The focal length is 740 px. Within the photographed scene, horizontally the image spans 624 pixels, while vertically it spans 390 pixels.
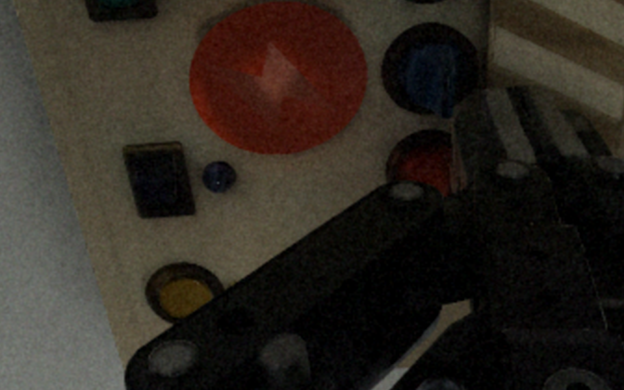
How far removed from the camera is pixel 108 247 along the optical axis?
0.209 m

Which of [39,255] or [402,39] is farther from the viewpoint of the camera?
[39,255]

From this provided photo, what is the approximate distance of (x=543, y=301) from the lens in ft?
0.286

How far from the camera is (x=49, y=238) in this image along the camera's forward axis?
24.7cm

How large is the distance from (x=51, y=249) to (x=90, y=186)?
0.061 meters

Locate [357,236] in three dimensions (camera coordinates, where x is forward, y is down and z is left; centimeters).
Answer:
(10.8, 0.6, -0.7)

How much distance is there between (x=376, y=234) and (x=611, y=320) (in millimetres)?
34

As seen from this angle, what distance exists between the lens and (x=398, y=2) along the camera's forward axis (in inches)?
6.72

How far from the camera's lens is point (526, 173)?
0.394ft

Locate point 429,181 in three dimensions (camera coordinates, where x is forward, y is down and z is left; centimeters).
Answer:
(18.5, -0.4, -3.0)

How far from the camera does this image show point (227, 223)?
0.668ft

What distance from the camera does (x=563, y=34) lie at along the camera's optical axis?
0.551 feet

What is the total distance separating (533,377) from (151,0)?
0.131m

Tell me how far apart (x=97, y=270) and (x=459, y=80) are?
114mm

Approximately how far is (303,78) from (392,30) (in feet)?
0.080

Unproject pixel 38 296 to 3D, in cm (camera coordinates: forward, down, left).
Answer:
(26.0, 3.5, 9.4)

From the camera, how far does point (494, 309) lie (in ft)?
0.284

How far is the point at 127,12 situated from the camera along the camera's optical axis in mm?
173

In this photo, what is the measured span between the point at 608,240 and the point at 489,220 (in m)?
0.018

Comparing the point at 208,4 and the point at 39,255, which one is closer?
the point at 208,4

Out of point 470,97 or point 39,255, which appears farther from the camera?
point 39,255
